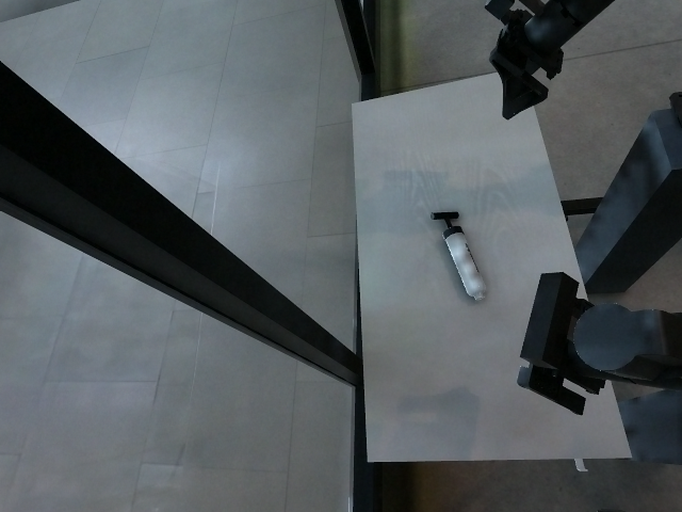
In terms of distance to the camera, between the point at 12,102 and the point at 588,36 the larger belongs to the point at 588,36.
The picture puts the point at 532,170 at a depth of 845 mm.
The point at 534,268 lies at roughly 767 mm from the camera.
